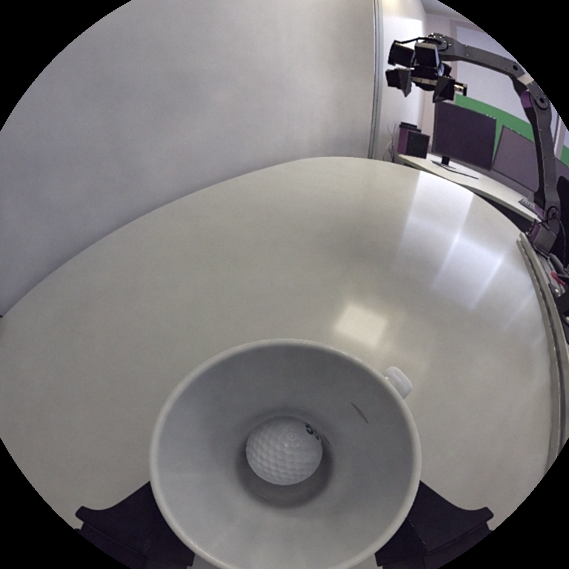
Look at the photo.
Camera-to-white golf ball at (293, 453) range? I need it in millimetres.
Approx. 86 mm
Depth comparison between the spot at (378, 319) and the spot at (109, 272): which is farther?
The spot at (109, 272)
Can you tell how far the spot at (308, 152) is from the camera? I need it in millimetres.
Approx. 895 mm
